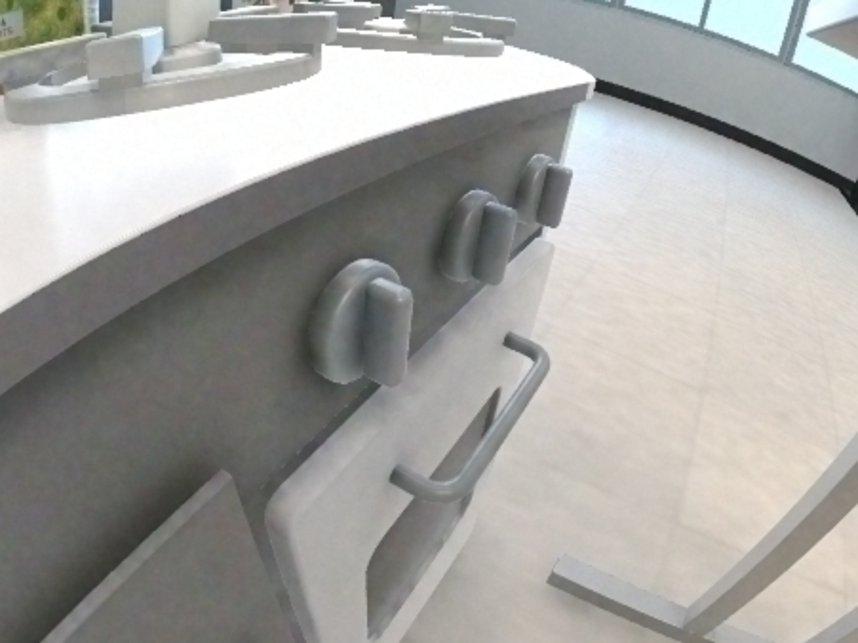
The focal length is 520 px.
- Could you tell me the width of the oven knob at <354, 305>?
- Something like 2.6cm.
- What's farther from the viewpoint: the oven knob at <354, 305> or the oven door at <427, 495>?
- The oven door is further away.
